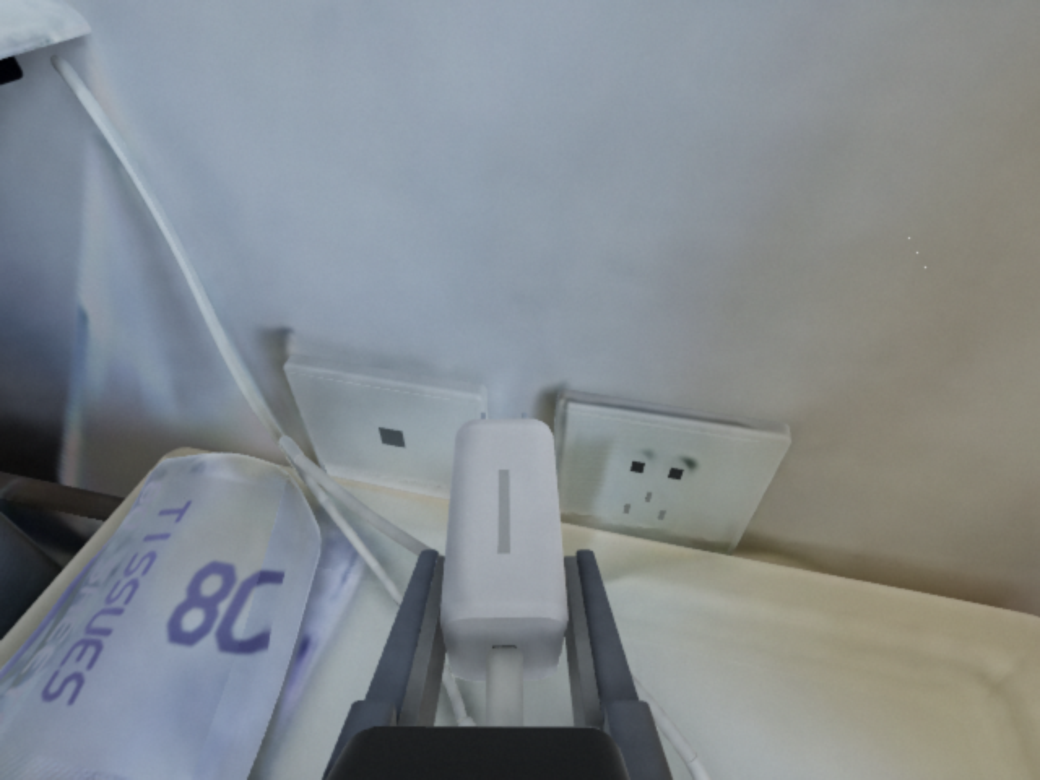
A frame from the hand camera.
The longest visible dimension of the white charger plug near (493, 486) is 5.4 centimeters.
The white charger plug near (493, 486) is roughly 2.6 centimeters across.
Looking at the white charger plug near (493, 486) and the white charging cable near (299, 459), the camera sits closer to the white charger plug.
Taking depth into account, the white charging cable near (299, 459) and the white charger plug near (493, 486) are 7.9 centimeters apart.
